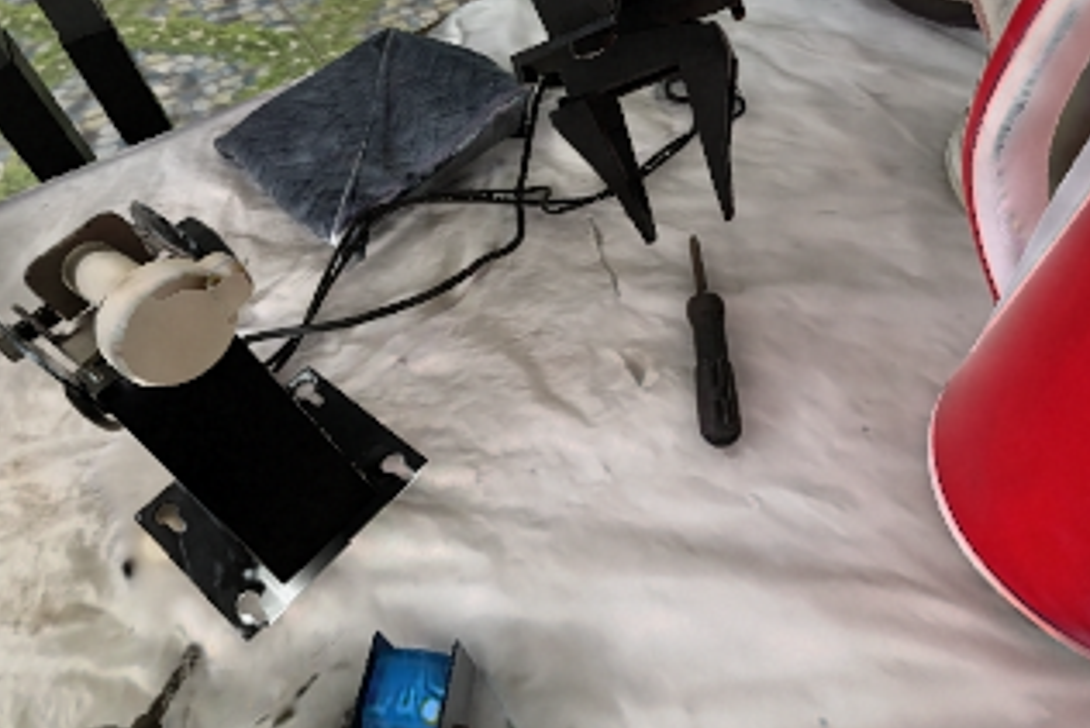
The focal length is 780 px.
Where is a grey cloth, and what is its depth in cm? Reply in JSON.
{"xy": [367, 143], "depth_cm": 49.9}
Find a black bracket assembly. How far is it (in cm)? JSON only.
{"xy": [253, 512], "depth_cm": 31.3}
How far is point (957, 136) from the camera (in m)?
0.475
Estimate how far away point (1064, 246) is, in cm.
26.9
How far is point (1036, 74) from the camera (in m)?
0.285
